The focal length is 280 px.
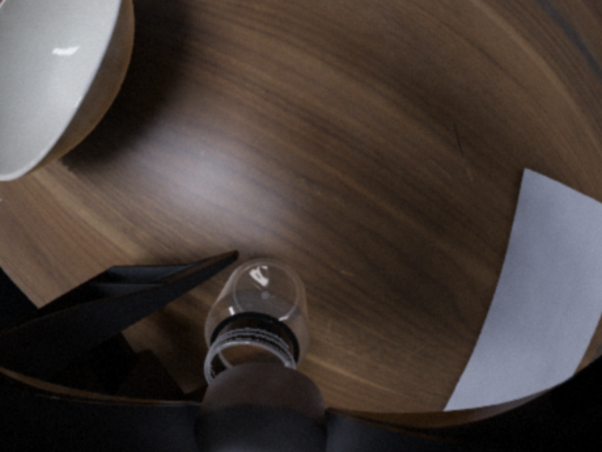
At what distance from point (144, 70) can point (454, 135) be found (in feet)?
0.651

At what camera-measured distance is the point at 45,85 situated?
126 millimetres

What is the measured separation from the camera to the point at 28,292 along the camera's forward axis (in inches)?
6.39

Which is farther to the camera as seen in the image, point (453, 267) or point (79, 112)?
point (453, 267)

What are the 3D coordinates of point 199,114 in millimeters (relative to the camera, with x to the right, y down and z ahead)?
(-58, -64, 147)

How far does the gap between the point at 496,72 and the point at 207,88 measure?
0.195 metres

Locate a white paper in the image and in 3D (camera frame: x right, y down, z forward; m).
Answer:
(528, 319), at (0.193, 0.079, 0.179)

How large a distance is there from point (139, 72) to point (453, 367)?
30.7 centimetres

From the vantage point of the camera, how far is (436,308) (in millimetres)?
174

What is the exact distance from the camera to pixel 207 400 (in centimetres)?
6.2

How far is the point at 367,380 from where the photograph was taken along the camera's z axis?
0.596 feet

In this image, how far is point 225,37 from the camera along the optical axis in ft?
0.457

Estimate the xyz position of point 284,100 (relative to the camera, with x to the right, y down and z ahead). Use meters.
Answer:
(-0.009, -0.070, 0.148)

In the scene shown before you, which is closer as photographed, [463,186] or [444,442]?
[444,442]

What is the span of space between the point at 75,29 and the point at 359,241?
0.795 ft

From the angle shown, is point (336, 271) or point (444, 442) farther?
point (336, 271)

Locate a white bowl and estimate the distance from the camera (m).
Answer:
(28, 114), 0.120 m

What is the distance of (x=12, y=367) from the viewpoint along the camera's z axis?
4.6cm

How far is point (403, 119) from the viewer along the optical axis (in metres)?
0.152
